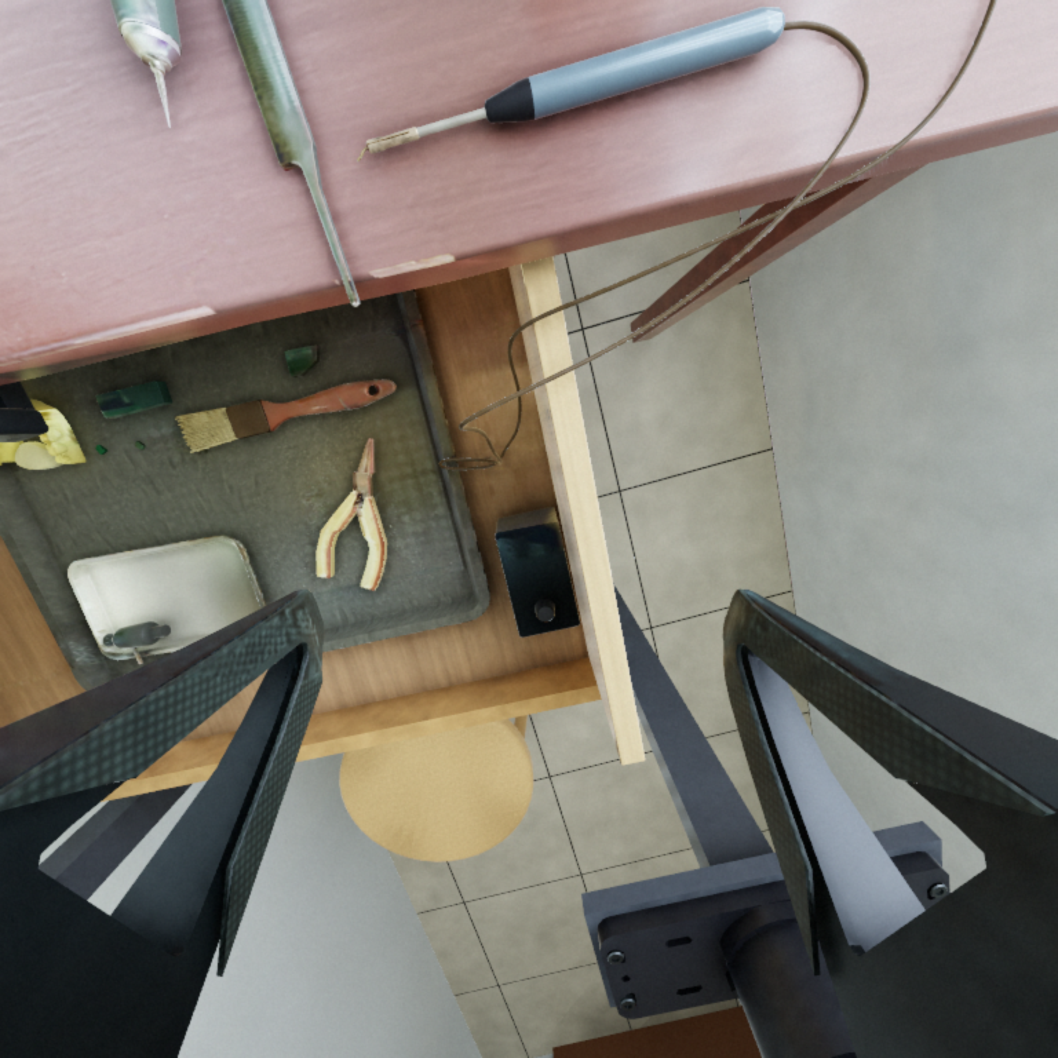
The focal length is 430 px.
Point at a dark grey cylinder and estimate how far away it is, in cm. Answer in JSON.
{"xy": [126, 641], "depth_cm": 36.8}
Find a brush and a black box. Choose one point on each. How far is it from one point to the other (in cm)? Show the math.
Brush: pixel (203, 424), depth ≈ 34.2 cm
Black box: pixel (533, 602), depth ≈ 33.7 cm
Offset across the image ≈ 29.6 cm
Depth offset = 34.2 − 33.7 = 0.5 cm
Straight-line distance = √(offset across the image² + depth offset²) = √(29.6² + 0.5²) = 29.6 cm
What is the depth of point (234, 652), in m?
0.07
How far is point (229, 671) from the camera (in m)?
0.07
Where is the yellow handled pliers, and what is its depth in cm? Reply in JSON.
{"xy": [364, 503], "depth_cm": 35.9}
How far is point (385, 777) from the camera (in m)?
0.75
